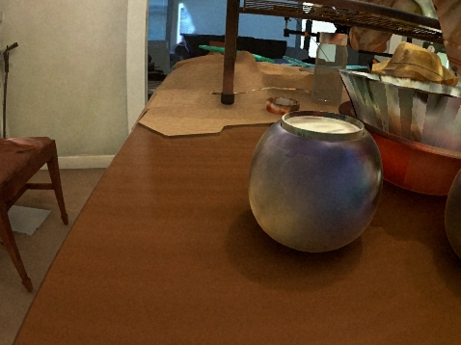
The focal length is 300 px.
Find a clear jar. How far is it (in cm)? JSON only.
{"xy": [332, 49], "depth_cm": 39.6}
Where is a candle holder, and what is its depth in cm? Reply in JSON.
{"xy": [321, 197], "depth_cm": 11.3}
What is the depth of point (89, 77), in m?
1.698
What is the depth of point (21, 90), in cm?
158.2
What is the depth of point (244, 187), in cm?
19.3
